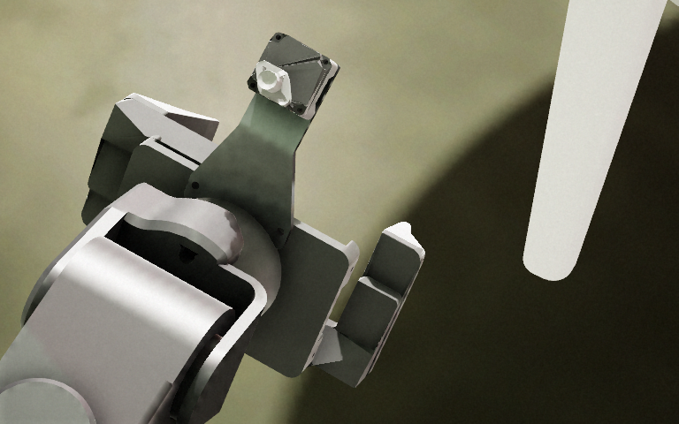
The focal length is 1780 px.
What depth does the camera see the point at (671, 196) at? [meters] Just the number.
1.80

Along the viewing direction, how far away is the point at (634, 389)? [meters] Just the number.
1.67

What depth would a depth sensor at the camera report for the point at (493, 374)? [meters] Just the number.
1.68

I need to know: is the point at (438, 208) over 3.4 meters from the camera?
No

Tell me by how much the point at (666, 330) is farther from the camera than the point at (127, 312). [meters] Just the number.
1.07

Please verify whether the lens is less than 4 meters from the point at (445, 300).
Yes

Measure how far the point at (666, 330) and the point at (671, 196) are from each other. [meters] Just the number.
0.16

